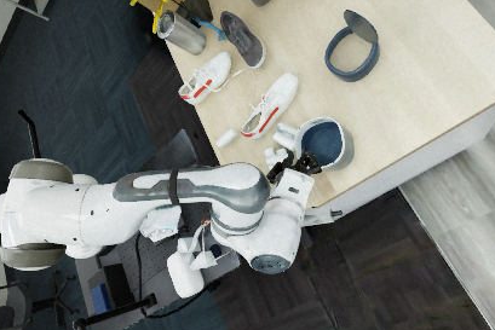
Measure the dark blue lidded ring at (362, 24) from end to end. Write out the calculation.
Physical span ≈ 15.7 cm
Edge pixels: (340, 79), (368, 20)
Span in the image = √((368 - 340)² + (79 - 20)²) = 65 px
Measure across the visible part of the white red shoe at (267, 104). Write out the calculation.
Physical span ≈ 23.8 cm
Edge pixels: (243, 135), (292, 73)
Span in the image = √((292 - 243)² + (135 - 73)²) = 79 px
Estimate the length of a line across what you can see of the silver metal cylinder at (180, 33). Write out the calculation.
Physical span ≈ 9.1 cm
Edge pixels: (175, 45), (187, 21)
Span in the image = √((187 - 175)² + (45 - 21)²) = 27 px
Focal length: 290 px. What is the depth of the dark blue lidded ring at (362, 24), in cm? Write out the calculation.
Distance from the camera = focal length · physical span / span in the image = 290 · 15.7 / 65 = 70.0 cm
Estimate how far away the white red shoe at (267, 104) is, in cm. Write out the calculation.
Distance from the camera = focal length · physical span / span in the image = 290 · 23.8 / 79 = 87.4 cm
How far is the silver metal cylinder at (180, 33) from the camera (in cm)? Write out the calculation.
Distance from the camera = focal length · physical span / span in the image = 290 · 9.1 / 27 = 97.7 cm
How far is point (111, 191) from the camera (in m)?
0.48
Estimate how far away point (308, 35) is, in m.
0.90
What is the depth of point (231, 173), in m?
0.48
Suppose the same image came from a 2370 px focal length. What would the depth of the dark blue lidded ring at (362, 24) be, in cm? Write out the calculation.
Distance from the camera = focal length · physical span / span in the image = 2370 · 15.7 / 65 = 572.4 cm
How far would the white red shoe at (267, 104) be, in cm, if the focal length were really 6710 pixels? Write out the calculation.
Distance from the camera = focal length · physical span / span in the image = 6710 · 23.8 / 79 = 2021.5 cm
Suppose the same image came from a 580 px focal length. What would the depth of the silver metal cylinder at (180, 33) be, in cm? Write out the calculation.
Distance from the camera = focal length · physical span / span in the image = 580 · 9.1 / 27 = 195.5 cm
